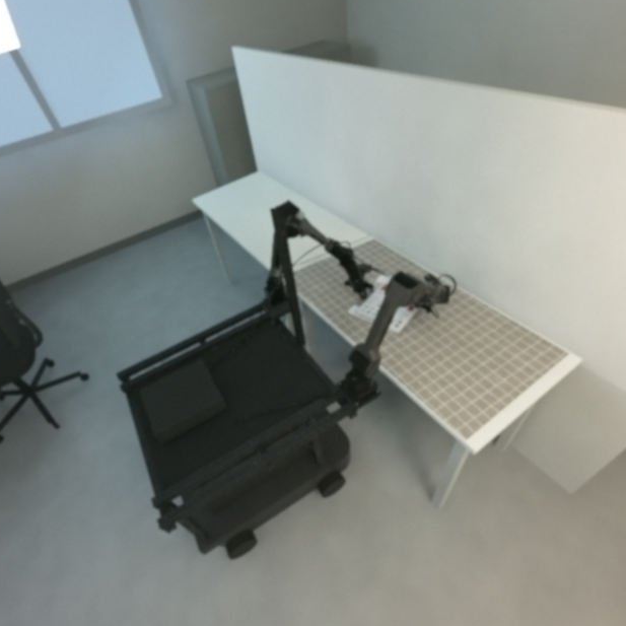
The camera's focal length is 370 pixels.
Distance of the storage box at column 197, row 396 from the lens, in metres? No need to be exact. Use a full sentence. The scene depth at the storage box at column 197, row 396 is 1.3 m.
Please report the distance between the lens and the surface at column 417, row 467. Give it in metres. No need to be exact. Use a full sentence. In camera coordinates, the surface at column 417, row 467 has a depth of 1.8 m.
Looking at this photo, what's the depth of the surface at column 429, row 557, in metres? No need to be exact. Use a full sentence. The surface at column 429, row 557 has a depth from the camera of 1.6 m.
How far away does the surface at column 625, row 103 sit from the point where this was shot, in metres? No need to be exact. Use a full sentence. The z-distance from the camera to the surface at column 625, row 103 is 2.2 m.
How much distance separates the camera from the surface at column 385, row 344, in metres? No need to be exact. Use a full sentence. The surface at column 385, row 344 is at a depth of 1.5 m.
